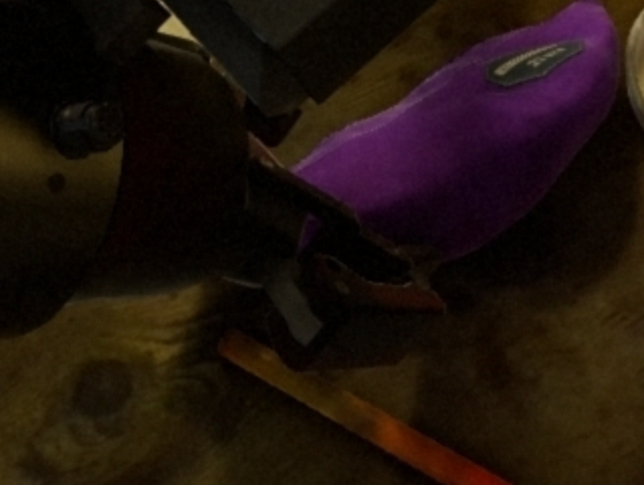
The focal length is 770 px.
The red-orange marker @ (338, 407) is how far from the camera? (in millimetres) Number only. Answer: 302
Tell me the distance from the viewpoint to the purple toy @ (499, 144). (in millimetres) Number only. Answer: 304
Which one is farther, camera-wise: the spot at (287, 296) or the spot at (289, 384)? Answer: spot at (289, 384)
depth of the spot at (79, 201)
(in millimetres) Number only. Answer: 150
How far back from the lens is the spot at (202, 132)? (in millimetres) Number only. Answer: 190
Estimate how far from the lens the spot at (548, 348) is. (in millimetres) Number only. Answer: 323
